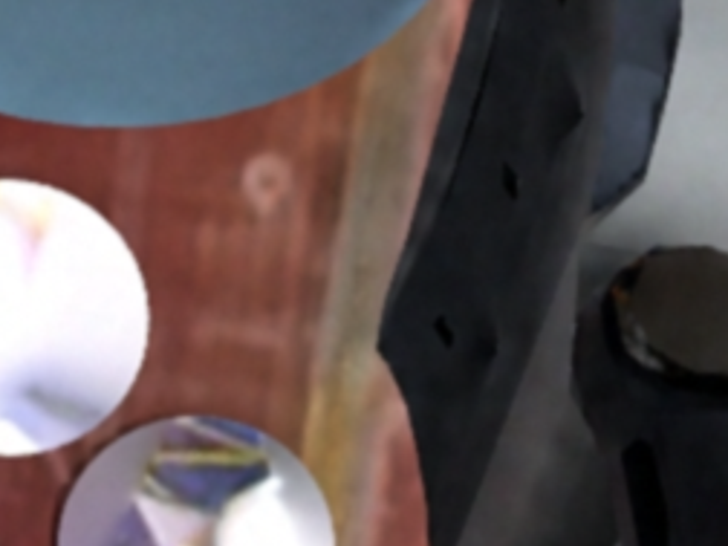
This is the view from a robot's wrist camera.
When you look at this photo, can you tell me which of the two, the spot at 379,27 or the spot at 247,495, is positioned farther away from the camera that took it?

the spot at 247,495

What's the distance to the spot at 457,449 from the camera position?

128 mm

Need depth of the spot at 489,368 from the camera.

123 mm

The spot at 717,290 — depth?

83 mm

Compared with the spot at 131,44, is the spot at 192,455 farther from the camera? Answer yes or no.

yes

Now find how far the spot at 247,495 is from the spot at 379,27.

210 mm

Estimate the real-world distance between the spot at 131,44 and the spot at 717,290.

68 mm

